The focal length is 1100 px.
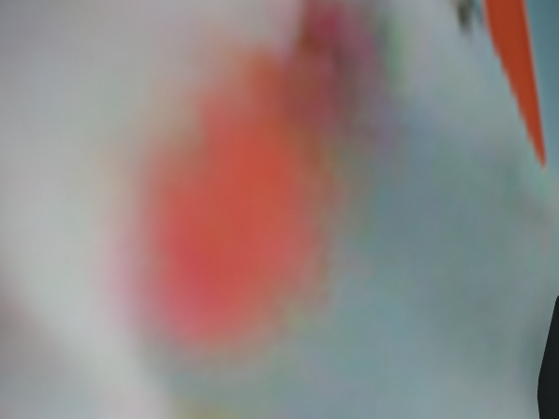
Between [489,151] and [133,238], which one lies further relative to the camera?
[489,151]

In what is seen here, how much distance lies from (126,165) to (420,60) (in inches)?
1.16

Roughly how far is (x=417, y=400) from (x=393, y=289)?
13 mm

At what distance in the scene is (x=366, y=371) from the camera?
3.72 inches

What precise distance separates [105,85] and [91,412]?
23 mm

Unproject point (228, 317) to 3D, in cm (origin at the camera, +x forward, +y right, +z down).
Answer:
(8.3, -0.4, 0.8)

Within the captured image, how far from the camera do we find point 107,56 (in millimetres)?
71

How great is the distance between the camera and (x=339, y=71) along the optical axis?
0.277ft

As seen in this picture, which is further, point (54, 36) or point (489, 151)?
point (489, 151)

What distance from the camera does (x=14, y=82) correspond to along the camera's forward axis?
6.6 cm

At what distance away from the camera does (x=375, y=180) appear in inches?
3.52

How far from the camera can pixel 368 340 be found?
94mm

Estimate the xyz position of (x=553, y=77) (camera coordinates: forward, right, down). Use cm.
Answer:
(10.7, 2.7, -1.3)

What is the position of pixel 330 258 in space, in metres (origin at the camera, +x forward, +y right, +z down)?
(0.088, 0.004, 0.004)

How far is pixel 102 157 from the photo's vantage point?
7.2 centimetres

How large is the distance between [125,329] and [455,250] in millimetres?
34

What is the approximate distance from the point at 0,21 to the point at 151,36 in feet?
0.04

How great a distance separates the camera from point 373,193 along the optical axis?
8.9 centimetres

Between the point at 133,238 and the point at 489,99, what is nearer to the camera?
the point at 133,238

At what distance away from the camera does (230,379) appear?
0.279 feet
